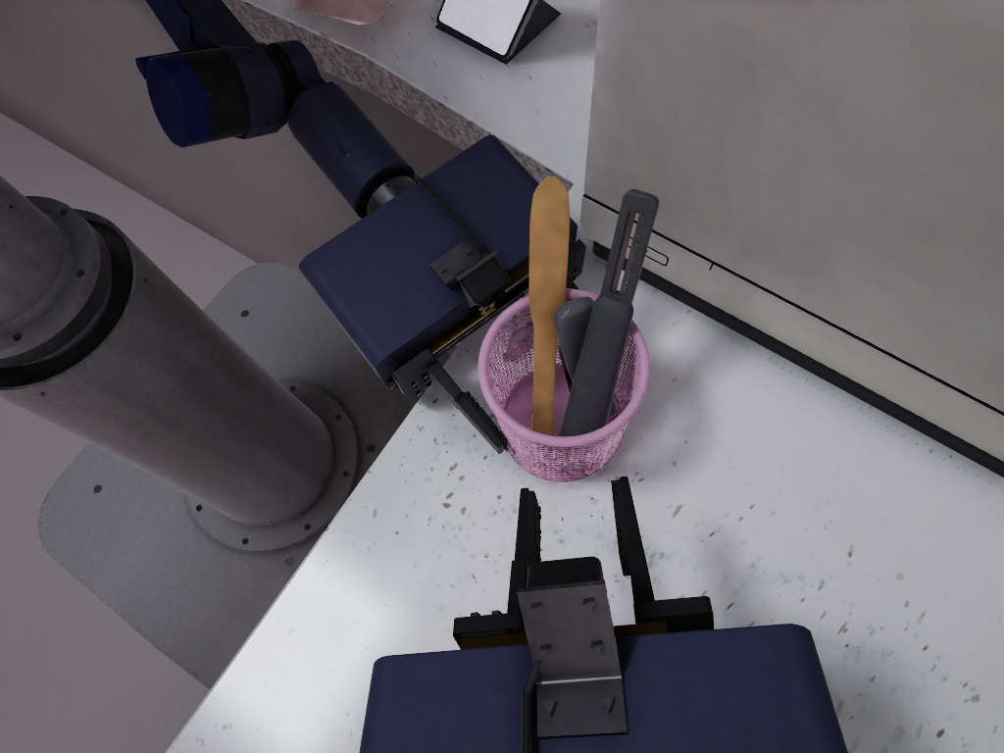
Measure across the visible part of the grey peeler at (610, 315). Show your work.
Actual size: about 2.0 cm
Opposite edges: (592, 311), (631, 321)
Size in pixels = sqrt((631 - 592)^2 + (321 - 311)^2) = 40 px
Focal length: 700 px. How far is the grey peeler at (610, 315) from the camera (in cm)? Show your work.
Depth = focal length * actual size / size in pixels = 700 * 2.0 / 40 = 35.0 cm
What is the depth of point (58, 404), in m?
0.549
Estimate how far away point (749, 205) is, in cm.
34.9
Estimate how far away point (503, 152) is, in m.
0.435
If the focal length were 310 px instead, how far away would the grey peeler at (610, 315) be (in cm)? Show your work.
Depth = focal length * actual size / size in pixels = 310 * 2.0 / 40 = 15.5 cm
